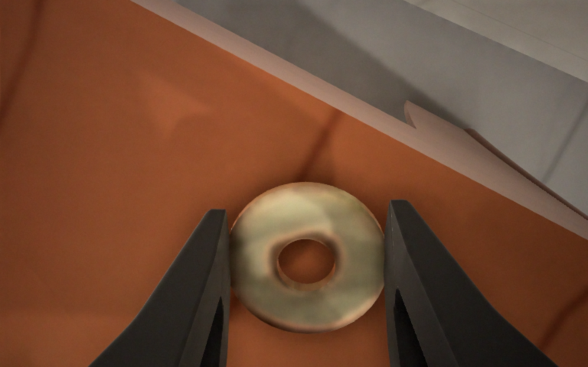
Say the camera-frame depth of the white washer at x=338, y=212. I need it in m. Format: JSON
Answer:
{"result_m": 0.111}
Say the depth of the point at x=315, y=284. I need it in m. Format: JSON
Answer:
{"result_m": 0.119}
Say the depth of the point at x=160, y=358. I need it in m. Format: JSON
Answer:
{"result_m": 0.073}
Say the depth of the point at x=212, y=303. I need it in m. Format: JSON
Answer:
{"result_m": 0.094}
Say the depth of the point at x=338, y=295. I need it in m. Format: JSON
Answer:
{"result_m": 0.118}
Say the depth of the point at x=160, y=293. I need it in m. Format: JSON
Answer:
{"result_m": 0.085}
